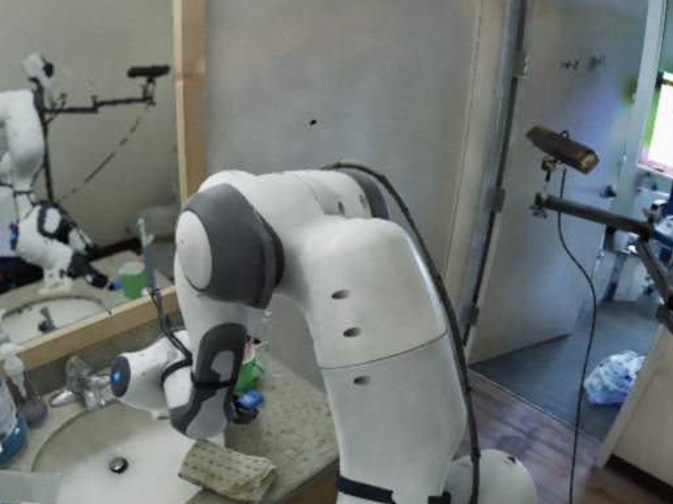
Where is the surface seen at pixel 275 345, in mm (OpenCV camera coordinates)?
(-197, 300, 1558)

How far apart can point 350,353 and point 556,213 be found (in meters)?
2.25

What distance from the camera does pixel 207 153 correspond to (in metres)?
1.13

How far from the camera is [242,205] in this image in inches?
15.29

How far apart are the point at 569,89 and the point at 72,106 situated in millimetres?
2010

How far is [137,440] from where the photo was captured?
41.19 inches

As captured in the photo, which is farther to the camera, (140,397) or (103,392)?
(103,392)

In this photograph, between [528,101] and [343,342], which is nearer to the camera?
[343,342]

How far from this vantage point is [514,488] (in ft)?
1.32

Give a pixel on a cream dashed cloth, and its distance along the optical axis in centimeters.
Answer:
[197, 462], 81.6 centimeters

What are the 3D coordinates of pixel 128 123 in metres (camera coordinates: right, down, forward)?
(-0.429, -0.275, 0.946)

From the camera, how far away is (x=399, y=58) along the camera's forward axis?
1523 mm

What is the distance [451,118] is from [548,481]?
157.2 centimetres

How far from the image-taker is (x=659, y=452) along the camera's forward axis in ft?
5.50

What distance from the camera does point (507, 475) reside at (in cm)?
41.3

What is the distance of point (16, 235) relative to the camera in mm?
834

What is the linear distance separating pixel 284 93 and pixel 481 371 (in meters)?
1.89

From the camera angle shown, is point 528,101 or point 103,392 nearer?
point 103,392
